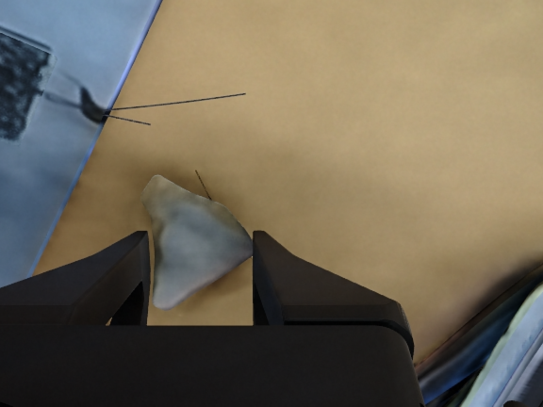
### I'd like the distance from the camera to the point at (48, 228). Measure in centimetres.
21.1cm

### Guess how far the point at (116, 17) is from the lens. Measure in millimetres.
169mm

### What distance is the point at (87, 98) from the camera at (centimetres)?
18.3cm

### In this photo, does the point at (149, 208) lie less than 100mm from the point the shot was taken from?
No

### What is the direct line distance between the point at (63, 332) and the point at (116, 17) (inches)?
3.1in

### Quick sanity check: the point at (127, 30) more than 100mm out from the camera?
Yes

